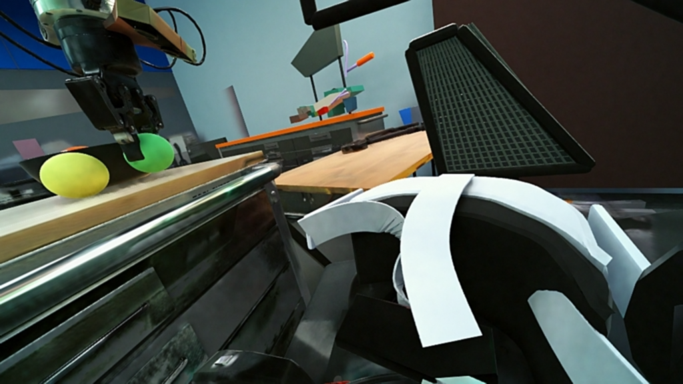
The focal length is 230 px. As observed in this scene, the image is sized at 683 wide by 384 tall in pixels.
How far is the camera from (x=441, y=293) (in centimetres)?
11.6

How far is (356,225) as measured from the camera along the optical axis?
0.170m

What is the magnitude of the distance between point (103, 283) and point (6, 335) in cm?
5.1

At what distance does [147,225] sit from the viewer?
19.2 centimetres

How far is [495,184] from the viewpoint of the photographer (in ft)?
0.598

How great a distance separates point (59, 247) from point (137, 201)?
0.220ft

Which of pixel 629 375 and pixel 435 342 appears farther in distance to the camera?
pixel 435 342

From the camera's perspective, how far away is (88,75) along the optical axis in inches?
11.35

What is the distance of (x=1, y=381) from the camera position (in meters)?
0.147

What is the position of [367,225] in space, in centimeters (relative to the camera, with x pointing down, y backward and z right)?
(2.5, -17.4, 2.0)

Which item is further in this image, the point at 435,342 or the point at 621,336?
the point at 621,336

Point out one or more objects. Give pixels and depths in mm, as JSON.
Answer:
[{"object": "green ball", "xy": [159, 153], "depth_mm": 341}]

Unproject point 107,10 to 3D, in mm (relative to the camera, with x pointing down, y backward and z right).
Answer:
(-230, -291, -296)

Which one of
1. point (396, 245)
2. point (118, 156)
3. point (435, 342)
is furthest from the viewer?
point (118, 156)

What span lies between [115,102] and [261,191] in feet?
0.738

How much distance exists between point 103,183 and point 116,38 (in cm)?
19.2

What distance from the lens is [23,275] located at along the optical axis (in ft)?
0.442

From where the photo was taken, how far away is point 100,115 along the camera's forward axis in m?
0.283
